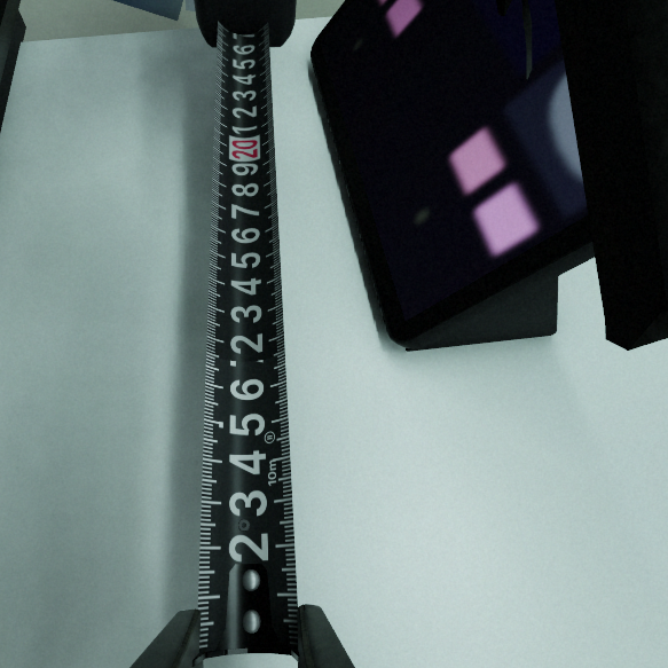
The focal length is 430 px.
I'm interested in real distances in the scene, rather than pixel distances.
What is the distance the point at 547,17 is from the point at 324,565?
21.4 cm

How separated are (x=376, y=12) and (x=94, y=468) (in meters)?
0.273

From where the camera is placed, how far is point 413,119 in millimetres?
218

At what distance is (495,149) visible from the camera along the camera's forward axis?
7.23 inches

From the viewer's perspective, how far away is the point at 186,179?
235 millimetres

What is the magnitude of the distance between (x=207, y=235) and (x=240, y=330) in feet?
0.372

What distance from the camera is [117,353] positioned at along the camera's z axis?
0.173 metres

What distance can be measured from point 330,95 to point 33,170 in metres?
0.174

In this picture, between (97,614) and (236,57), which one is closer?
(97,614)

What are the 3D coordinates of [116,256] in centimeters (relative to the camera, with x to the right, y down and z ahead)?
(-11.3, -3.7, 20.1)

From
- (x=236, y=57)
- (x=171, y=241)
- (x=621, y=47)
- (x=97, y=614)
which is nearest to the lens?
(x=621, y=47)

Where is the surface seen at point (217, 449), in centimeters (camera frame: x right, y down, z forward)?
(-3.2, 3.0, 10.0)

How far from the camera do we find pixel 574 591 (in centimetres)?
15.1

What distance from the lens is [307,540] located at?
14.5cm

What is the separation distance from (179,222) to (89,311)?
66 mm

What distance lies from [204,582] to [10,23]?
0.363 metres

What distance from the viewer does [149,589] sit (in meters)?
0.127

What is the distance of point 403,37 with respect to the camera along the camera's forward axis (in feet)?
0.785

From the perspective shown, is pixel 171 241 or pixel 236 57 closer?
pixel 236 57

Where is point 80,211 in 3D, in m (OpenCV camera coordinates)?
(-0.139, -0.063, 0.214)

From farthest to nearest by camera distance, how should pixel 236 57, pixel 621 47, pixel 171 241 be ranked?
pixel 171 241, pixel 236 57, pixel 621 47

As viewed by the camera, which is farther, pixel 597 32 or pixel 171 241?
pixel 171 241

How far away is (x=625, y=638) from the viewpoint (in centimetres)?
14.6
